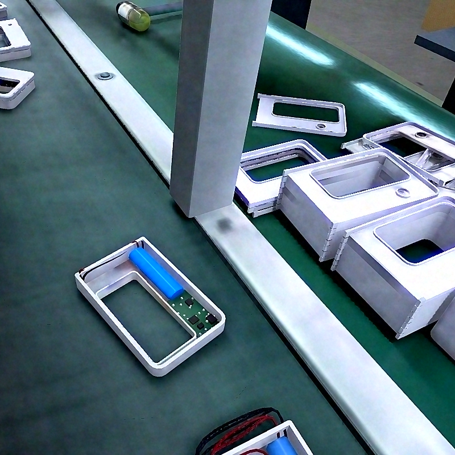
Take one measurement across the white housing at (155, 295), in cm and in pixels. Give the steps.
Physical span: about 6.4 cm
Edge pixels: (114, 331), (182, 274)
Apparent span = sqrt((182 - 114)^2 + (331 - 274)^2) = 89 px
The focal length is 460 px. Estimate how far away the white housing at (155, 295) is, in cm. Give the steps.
Depth = focal length * physical span / apparent span = 460 * 6.4 / 89 = 33.1 cm
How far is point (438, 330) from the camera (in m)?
0.296
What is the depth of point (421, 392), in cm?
27.5
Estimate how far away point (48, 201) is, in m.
0.410
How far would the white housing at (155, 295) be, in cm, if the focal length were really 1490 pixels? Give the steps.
Depth = focal length * physical span / apparent span = 1490 * 6.4 / 89 = 107.1 cm
